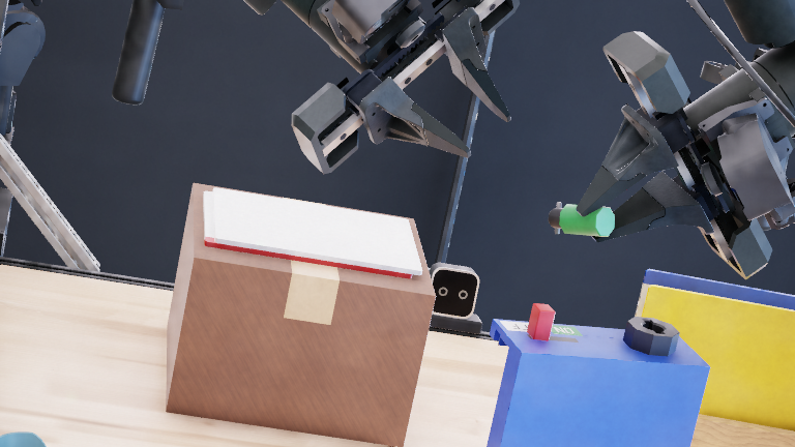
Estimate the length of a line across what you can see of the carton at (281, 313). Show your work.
Physical span: about 20.6 cm
Opposite edges: (172, 296), (427, 337)
Span in the image = sqrt((427 - 172)^2 + (337 - 296)^2) = 258 px
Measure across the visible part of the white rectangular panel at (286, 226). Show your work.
Physical span: about 16.0 cm
Opposite edges: (213, 214), (415, 247)
Span in the image = sqrt((415 - 213)^2 + (247 - 214)^2) = 205 px
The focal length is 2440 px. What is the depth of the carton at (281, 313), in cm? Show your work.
Distance = focal length * physical span / span in the image = 2440 * 20.6 / 258 = 194.8 cm
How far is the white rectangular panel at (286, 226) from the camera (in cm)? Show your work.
Distance = focal length * physical span / span in the image = 2440 * 16.0 / 205 = 190.4 cm
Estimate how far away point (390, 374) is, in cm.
184.8
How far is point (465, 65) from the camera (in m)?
1.662
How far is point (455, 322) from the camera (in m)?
2.131
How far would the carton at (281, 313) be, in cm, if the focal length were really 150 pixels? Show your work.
Distance = focal length * physical span / span in the image = 150 * 20.6 / 258 = 12.0 cm
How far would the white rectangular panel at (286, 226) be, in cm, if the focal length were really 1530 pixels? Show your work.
Distance = focal length * physical span / span in the image = 1530 * 16.0 / 205 = 119.4 cm
